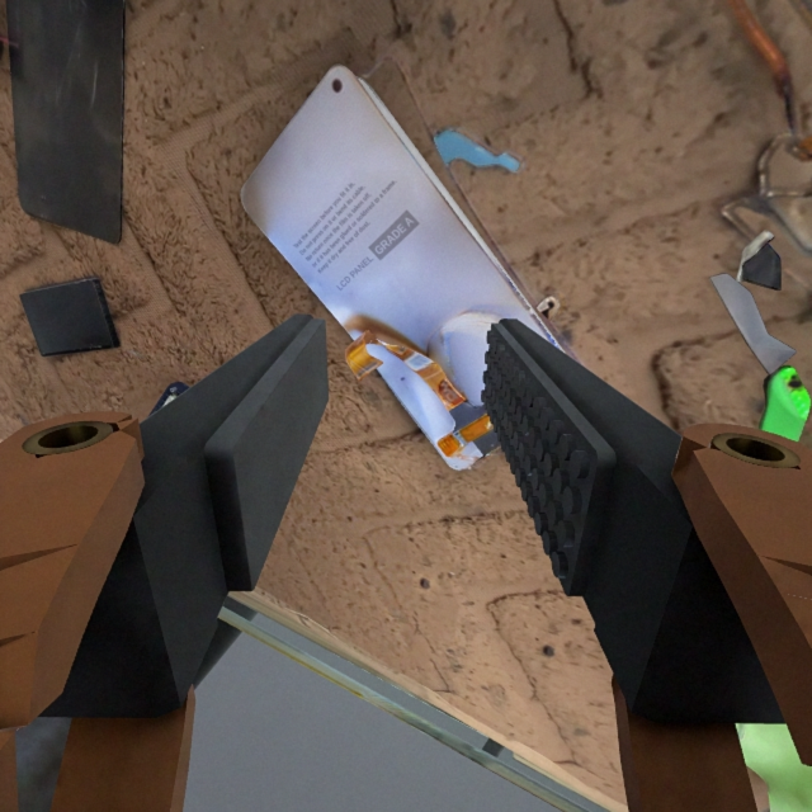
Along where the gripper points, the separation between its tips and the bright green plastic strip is six centimetres.
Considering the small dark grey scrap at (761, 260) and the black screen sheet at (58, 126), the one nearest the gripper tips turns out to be the small dark grey scrap.
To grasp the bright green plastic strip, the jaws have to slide right.
